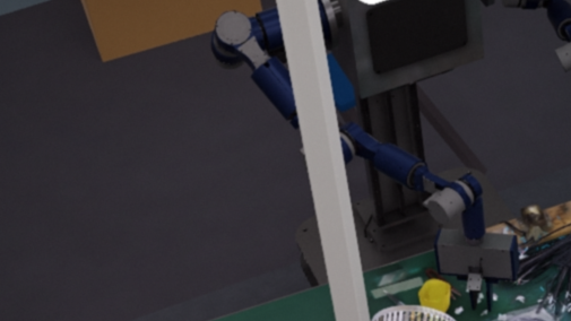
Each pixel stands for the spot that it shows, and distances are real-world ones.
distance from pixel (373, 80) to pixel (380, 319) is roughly 0.57 meters
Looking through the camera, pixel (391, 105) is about 3.71 meters away.
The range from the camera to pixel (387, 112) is 3.73 meters.
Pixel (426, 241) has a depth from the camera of 3.93 meters.
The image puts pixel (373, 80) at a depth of 3.30 meters.
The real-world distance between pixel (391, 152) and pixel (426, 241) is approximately 0.91 meters.
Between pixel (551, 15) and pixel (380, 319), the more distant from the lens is pixel (551, 15).
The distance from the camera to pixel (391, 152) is 3.05 meters.
